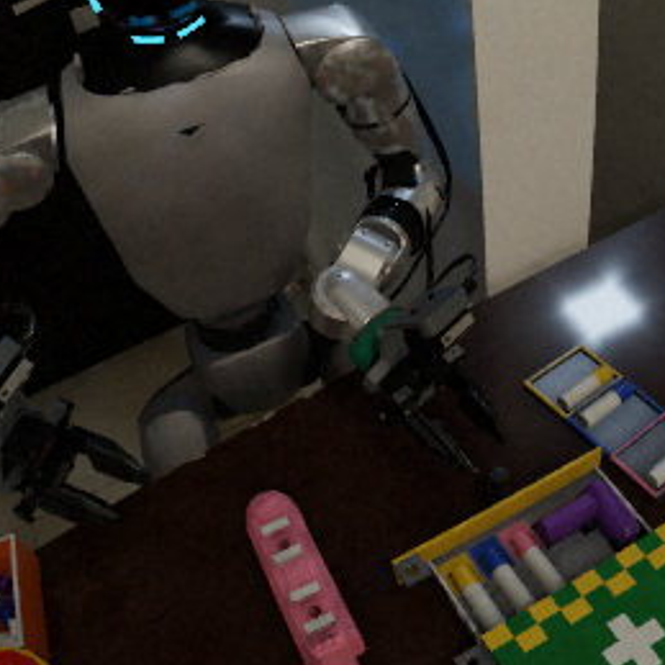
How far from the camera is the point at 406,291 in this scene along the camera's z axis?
1.191m

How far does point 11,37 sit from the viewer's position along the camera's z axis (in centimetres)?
138.2

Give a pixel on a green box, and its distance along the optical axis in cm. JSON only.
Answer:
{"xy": [643, 638], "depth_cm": 46.0}

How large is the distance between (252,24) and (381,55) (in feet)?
0.355

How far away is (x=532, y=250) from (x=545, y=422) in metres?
0.258

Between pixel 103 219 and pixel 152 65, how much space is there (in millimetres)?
146

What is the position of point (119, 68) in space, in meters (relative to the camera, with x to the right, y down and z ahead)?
(-0.169, -0.211, 0.552)

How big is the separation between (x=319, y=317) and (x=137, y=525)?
26.8cm

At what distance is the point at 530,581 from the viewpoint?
1.804 ft

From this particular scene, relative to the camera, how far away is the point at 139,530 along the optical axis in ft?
2.229

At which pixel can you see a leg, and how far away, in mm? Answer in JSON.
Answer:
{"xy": [288, 578], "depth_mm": 569}

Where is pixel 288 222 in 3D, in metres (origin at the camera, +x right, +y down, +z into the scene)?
(-0.041, -0.104, 0.696)

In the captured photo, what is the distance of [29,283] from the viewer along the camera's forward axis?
175.1cm

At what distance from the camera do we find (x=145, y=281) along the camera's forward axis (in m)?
0.707

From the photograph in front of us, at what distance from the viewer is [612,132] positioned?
0.831 m

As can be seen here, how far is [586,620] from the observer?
0.479 meters
